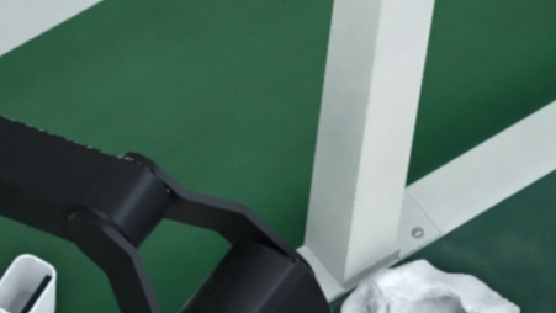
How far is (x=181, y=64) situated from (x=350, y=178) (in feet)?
0.725

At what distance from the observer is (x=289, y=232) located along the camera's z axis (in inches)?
100.78

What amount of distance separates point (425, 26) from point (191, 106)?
0.305 metres

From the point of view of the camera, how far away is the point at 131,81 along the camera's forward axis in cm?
261.1

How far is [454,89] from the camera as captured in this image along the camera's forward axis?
262.3cm

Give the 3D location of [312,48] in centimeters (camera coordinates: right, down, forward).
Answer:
(2.2, -6.8, 263.3)

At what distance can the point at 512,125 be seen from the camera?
2.611 meters

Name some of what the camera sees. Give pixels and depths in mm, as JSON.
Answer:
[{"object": "white housing", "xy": [19, 303], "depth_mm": 2519}]

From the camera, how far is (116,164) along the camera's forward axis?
7.014ft

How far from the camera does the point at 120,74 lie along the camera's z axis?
2614 millimetres

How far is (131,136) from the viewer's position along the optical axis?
2590mm

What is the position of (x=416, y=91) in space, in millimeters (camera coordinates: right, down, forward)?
(79, -37, 2390)

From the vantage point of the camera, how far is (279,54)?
262.9 cm
